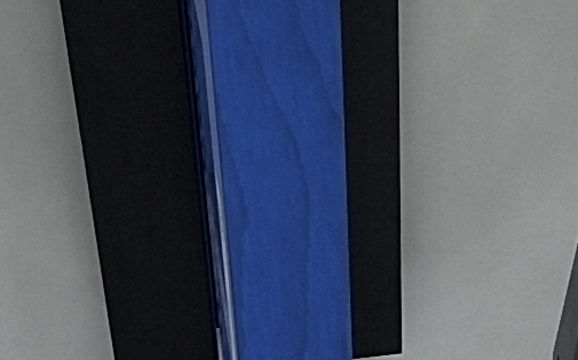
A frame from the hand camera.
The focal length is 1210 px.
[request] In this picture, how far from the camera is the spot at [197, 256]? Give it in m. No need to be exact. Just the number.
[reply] 0.24
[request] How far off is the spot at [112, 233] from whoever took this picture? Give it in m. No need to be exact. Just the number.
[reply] 0.23
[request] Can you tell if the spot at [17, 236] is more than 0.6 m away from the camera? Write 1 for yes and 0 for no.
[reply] 0
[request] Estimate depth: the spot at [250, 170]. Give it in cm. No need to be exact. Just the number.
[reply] 14
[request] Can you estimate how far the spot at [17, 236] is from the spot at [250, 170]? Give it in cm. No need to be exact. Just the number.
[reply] 13
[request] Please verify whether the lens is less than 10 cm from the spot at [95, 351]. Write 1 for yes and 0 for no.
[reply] 0
